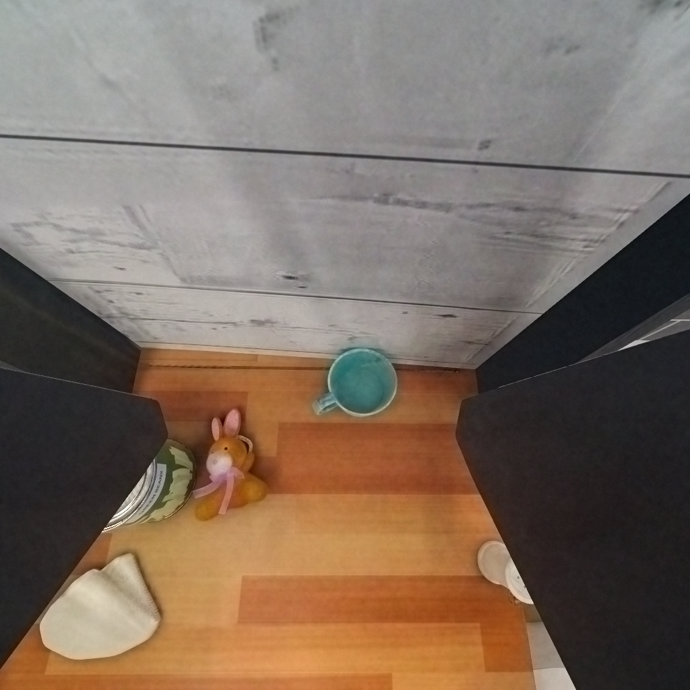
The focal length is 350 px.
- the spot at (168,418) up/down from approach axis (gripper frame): down by 147 mm
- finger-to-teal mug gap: 246 mm
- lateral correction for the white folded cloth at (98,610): left
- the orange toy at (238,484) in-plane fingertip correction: left by 76 mm; down by 166 mm
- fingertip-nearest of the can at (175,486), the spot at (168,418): the can at (175,486)
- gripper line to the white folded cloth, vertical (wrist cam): down by 235 mm
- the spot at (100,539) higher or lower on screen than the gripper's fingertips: lower
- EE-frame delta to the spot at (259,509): left by 63 mm; down by 198 mm; forward by 127 mm
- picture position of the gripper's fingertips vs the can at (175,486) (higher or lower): higher
